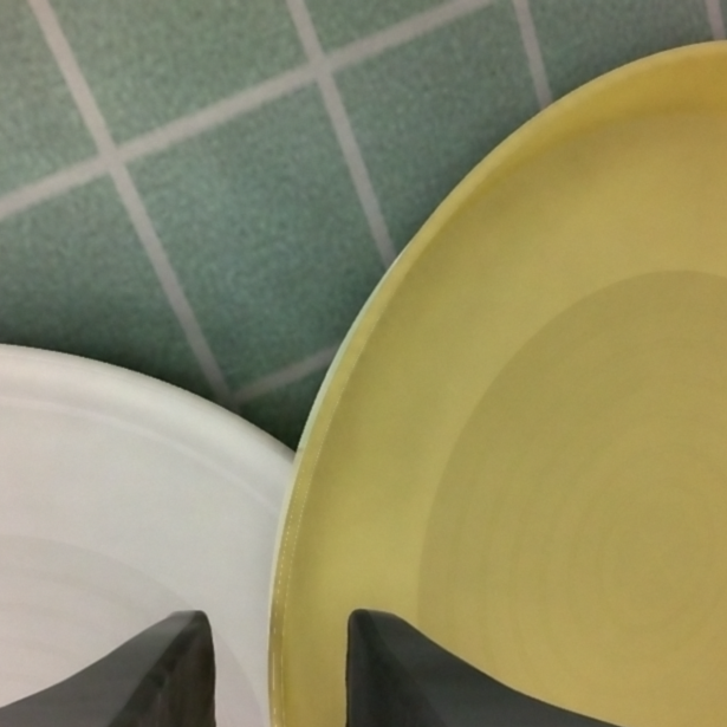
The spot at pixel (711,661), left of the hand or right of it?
right
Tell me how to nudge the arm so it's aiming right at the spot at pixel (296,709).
0.3 centimetres right, then 1.4 centimetres down
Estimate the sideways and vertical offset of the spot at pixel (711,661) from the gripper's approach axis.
9.3 centimetres right, then 2.5 centimetres down
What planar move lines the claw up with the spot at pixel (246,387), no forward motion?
0.6 centimetres left, then 3.6 centimetres up
